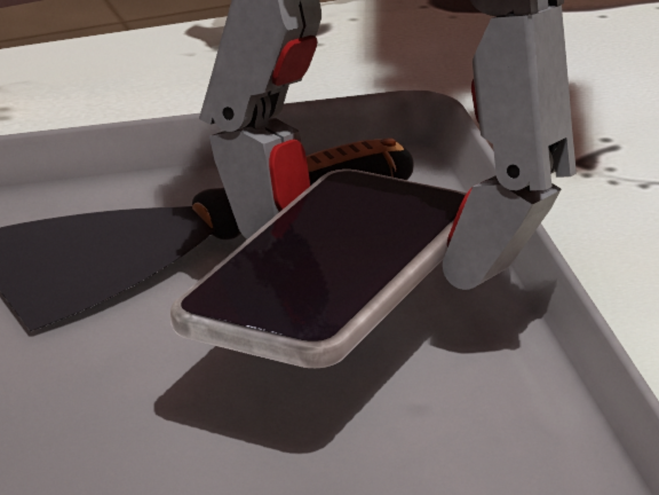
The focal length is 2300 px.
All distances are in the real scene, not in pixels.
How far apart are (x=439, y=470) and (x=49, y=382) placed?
0.177 meters

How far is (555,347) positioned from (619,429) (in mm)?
75

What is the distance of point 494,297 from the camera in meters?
1.029

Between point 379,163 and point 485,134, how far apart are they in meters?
0.153

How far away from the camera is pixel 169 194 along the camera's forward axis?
112.6 cm

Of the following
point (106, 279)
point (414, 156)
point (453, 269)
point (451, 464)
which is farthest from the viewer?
point (414, 156)

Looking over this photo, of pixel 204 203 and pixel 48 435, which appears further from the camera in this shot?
pixel 204 203

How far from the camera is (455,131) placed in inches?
45.13

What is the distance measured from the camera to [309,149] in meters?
1.162

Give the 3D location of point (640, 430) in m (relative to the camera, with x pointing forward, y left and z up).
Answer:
(0.908, -0.123, -0.072)

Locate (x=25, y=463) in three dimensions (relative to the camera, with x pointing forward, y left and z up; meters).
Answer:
(0.919, 0.121, -0.086)

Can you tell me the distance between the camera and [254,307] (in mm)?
923

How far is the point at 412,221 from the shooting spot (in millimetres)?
987

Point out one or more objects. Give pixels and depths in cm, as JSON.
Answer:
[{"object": "black phone", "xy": [294, 315], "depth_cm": 91.6}, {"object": "black scraper spatula", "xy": [66, 285], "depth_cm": 103.6}]

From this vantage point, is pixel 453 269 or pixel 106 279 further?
pixel 106 279

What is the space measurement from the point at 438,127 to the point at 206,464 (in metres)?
0.307

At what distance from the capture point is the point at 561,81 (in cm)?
95.8

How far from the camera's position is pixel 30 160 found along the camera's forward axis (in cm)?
113.5
